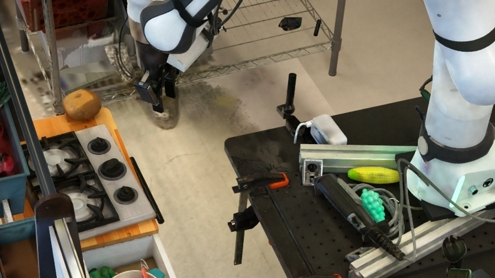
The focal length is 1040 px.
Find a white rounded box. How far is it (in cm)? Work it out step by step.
Location: (328, 131)
Endpoints: (316, 141), (337, 125)
Apparent size = sqrt((337 - 316)^2 + (141 - 125)^2) = 26 px
True size ≈ 5.3 cm
Distance from the camera = focal length * true size / apparent size = 1040 * 5.3 / 26 = 212.0 cm
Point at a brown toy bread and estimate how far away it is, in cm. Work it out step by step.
Location: (77, 110)
Endpoints: (63, 111), (100, 98)
Apparent size = sqrt((100 - 63)^2 + (111 - 98)^2) = 39 px
True size ≈ 8.5 cm
Distance from the camera = focal length * true size / apparent size = 1040 * 8.5 / 39 = 226.7 cm
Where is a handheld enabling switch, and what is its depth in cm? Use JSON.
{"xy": [353, 211], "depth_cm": 190.6}
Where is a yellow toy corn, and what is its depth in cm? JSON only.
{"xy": [376, 178], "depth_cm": 200.8}
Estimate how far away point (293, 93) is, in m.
2.101
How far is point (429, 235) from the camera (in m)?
1.890
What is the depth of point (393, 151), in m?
2.039
